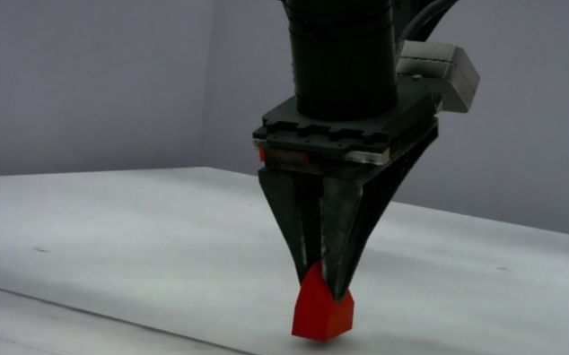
Between the point at (x=368, y=26) and the point at (x=108, y=247), which is at greater depth? Answer in a sentence.
Answer:
The point at (x=108, y=247) is deeper.
What distance is the red toy brick at (x=309, y=308) from the camera at? [centimetres] Answer in a sentence.
Answer:
The depth is 93.8 centimeters.
I'm wondering how far the point at (x=322, y=218) is from the red toy brick at (x=309, y=308). [centimetres] Tell me briefly.
Answer:
About 5.1 centimeters.
What is the distance between the camera and the point at (x=183, y=205)? [centimetres] Tell me briefly.
Answer:
Looks like 146.6 centimeters.
Can you tell how far the point at (x=397, y=142) is from the camera? [centimetres] Answer in a sentence.
Answer:
I'd estimate 94.2 centimeters.
Quick one: depth of the point at (x=322, y=218)? [centimetres] Answer in a sentence.
Answer:
The point at (x=322, y=218) sits about 93.0 centimeters away.
distance camera the point at (x=354, y=191)
[centimetres] Answer in a sentence.
Answer:
I'd estimate 91.2 centimeters.
